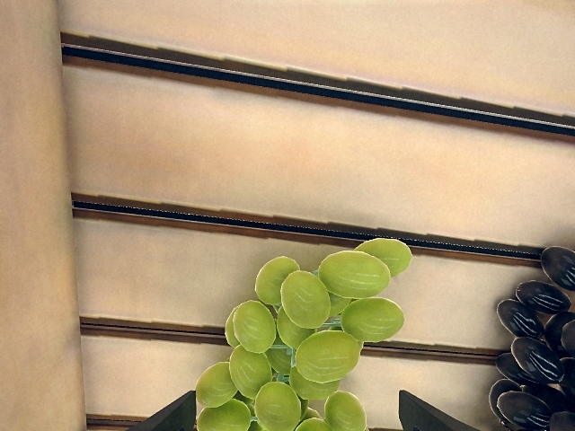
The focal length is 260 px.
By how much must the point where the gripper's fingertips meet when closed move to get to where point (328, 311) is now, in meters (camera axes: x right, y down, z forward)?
(0.011, -0.055, -0.026)

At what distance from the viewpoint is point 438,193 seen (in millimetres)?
141

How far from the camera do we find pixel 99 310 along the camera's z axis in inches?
5.77

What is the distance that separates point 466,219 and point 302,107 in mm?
112

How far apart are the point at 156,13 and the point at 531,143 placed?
0.197m

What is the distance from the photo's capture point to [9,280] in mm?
103

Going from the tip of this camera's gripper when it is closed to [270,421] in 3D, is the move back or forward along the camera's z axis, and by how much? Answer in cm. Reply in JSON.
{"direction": "back", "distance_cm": 2.0}

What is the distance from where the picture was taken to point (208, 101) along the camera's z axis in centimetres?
12.3

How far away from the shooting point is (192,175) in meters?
0.131

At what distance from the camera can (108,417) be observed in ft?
0.542

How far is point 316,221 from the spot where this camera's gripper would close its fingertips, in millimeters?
91

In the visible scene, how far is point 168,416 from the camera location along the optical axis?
0.319ft

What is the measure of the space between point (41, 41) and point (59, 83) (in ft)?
0.053

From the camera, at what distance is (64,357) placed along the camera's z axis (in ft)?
0.454

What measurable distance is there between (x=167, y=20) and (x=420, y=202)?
15.3 cm

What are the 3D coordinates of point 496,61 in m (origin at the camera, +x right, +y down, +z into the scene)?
(0.103, -0.076, 0.126)

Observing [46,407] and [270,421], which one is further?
[46,407]

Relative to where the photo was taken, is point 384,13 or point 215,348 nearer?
point 384,13

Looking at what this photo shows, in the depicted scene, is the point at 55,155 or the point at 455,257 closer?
the point at 55,155

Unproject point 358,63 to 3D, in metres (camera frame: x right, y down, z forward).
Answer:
(0.034, -0.073, 0.123)

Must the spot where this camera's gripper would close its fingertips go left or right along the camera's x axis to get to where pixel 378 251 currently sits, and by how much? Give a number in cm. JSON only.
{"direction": "right", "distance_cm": 3.5}

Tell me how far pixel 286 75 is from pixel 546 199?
16.1 centimetres

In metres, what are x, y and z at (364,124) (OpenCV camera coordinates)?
(0.039, -0.046, 0.130)

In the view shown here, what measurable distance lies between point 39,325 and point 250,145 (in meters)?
0.131

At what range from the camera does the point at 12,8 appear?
0.092m
